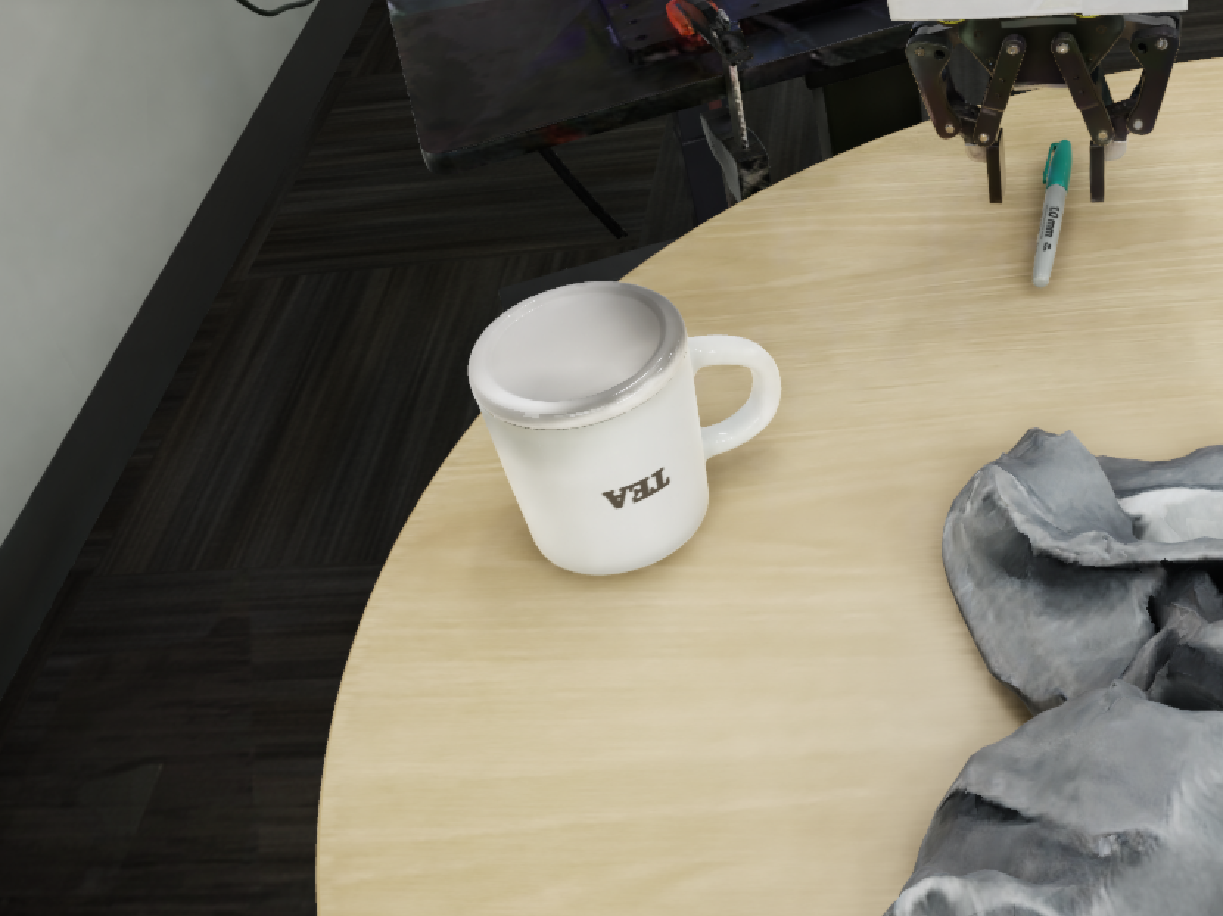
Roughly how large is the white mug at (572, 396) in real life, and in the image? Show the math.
Real size ≈ 12.7 cm
Edges: (481, 335), (708, 489)
Size in the image = √((708 − 481)² + (489 − 335)²) = 274 px
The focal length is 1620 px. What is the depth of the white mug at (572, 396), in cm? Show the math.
Depth = focal length × real size ÷ size in the image = 1620 × 12.7 ÷ 274 = 75.1 cm
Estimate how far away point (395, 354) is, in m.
2.23
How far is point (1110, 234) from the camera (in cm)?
88.8
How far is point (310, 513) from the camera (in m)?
2.01
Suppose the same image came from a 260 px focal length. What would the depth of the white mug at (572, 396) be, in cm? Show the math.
Depth = focal length × real size ÷ size in the image = 260 × 12.7 ÷ 274 = 12.1 cm
